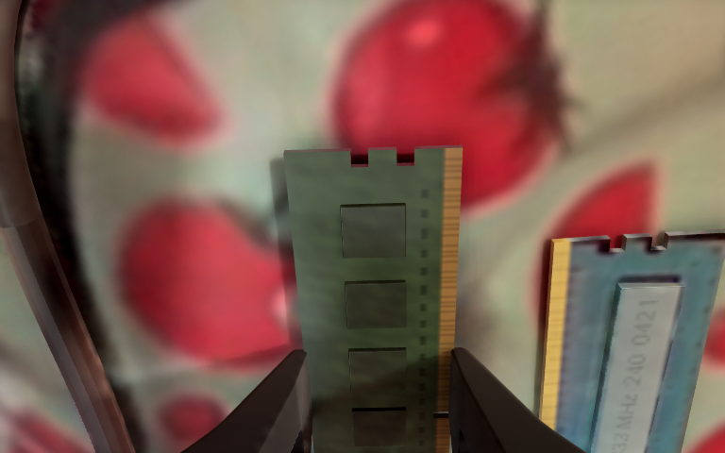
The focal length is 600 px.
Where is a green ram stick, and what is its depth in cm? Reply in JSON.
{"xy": [396, 305], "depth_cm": 10.1}
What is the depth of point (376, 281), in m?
0.100
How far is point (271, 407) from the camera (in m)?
0.083
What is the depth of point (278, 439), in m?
0.081
